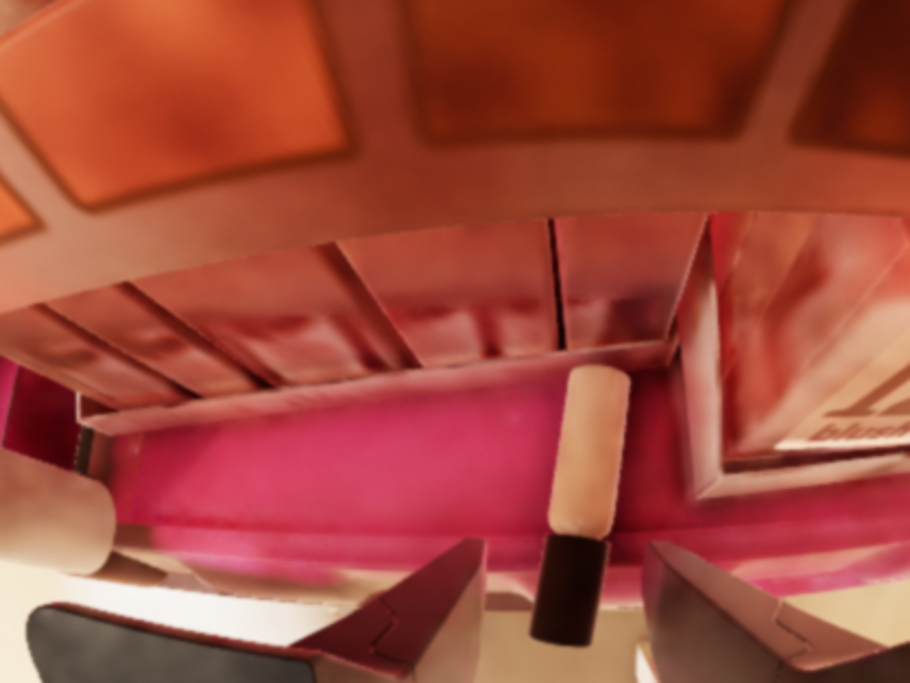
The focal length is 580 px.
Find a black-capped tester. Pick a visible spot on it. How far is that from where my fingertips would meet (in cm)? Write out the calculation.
Where the fingertips would meet: at (565, 567), depth: about 10.7 cm
Black-capped tester: at (579, 507), depth: about 12.1 cm
Ahead = object depth - fingertip depth = 12.1 - 10.7 = 1.4 cm
Right of the fingertips: about 0.4 cm
Down from the fingertips: about -0.9 cm
Distance = sqrt(ahead^2 + right^2 + down^2) = sqrt(1.4^2 + 0.4^2 + (-0.9)^2) = 1.7 cm
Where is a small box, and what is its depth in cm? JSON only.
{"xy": [832, 354], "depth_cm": 7.0}
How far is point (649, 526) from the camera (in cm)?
13.2
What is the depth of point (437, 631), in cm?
6.4
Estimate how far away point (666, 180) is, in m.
0.044
